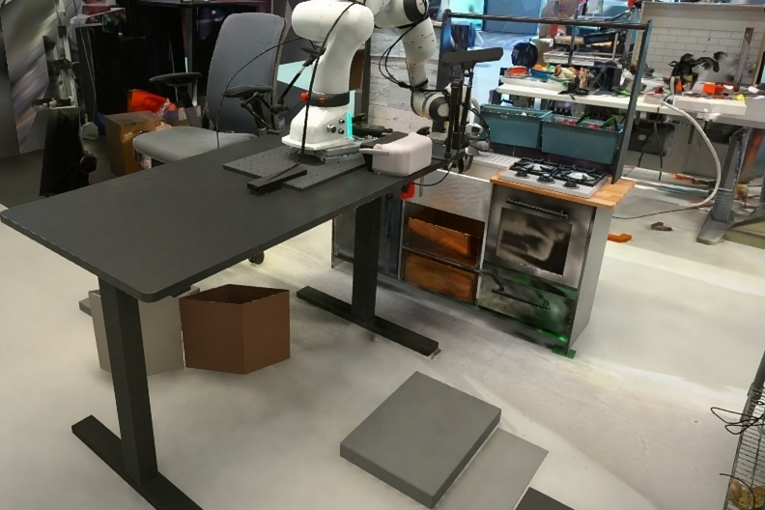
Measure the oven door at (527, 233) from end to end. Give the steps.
Real size ≈ 32.9 cm
Endpoints: (487, 225), (586, 247)
Size in pixels = sqrt((586 - 487)^2 + (247 - 225)^2) = 101 px
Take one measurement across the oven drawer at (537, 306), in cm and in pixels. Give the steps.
Real size ≈ 32.2 cm
Endpoints: (480, 287), (570, 317)
Size in pixels = sqrt((570 - 480)^2 + (317 - 287)^2) = 95 px
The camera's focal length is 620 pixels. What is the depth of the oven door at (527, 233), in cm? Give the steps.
Distance from the camera = focal length * real size / size in pixels = 620 * 32.9 / 101 = 202.0 cm
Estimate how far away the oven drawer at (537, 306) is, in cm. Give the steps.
Distance from the camera = focal length * real size / size in pixels = 620 * 32.2 / 95 = 210.1 cm
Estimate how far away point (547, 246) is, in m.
2.080
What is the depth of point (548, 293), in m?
2.119
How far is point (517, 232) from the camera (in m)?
2.135
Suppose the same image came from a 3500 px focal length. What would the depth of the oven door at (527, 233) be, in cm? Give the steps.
Distance from the camera = focal length * real size / size in pixels = 3500 * 32.9 / 101 = 1140.1 cm
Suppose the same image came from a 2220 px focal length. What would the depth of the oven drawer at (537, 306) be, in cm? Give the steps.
Distance from the camera = focal length * real size / size in pixels = 2220 * 32.2 / 95 = 752.5 cm
